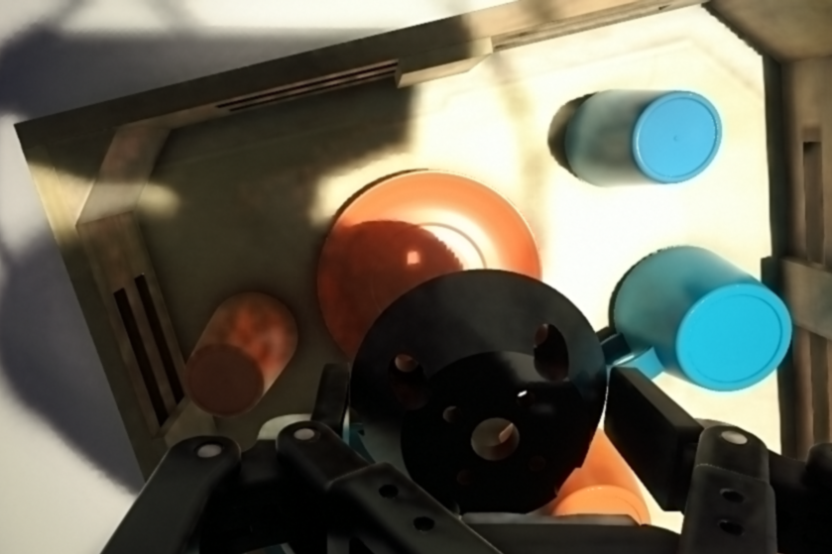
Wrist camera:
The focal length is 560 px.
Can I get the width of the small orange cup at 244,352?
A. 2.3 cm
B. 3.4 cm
B.
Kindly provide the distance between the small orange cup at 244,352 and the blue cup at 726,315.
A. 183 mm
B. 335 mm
A.
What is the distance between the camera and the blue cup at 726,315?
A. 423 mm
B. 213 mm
B.
